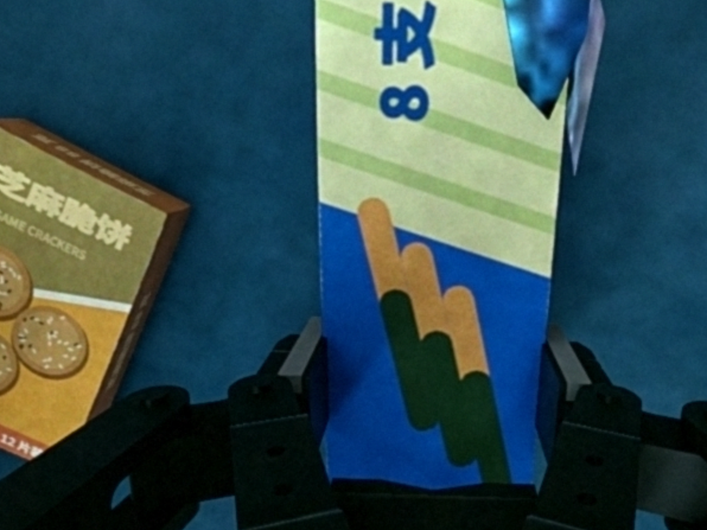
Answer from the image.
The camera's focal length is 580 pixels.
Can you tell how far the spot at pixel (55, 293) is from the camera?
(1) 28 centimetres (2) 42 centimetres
(1) 28 centimetres
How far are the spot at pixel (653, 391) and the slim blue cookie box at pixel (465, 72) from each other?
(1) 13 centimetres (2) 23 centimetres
(2) 23 centimetres
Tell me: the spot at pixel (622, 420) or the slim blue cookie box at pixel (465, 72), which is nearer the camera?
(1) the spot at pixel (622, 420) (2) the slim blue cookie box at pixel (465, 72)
(1) the spot at pixel (622, 420)
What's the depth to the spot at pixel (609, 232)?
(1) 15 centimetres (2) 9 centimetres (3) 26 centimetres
(3) 26 centimetres
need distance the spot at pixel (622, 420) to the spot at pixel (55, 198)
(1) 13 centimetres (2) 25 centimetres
(2) 25 centimetres
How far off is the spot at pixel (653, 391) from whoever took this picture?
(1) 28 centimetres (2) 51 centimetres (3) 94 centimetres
(1) 28 centimetres
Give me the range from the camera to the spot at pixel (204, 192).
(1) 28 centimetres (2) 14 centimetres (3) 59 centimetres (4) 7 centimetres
(1) 28 centimetres
